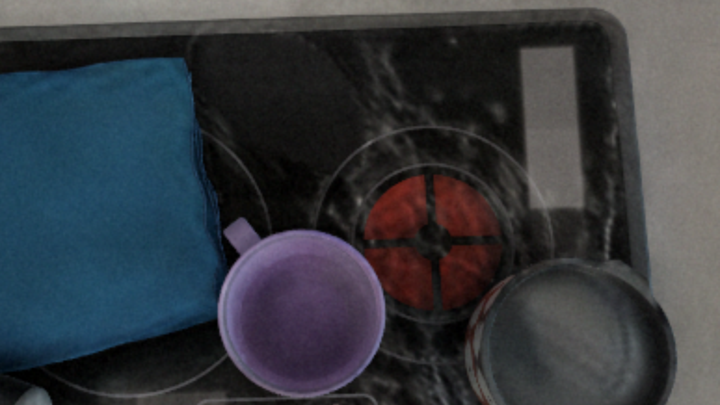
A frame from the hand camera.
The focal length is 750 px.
1. Give me the depth of the purple cup at x=283, y=316. I need it in centimetres. Leave out the unit.
27.2
2. How far away does pixel x=622, y=110 sit from the point where this was shot? I need it in centimetres. Leave out the unit.
29.7
3. Depth estimate for the blue folded cloth at x=10, y=184, please. I need it in centimetres. Leave out the unit.
27.1
4. Camera distance of the patterned bowl at x=475, y=324? I need it in centimetres. Leave out the unit.
26.4
5. Camera distance of pixel x=373, y=182? I need it in centimetres. Leave out the unit.
28.7
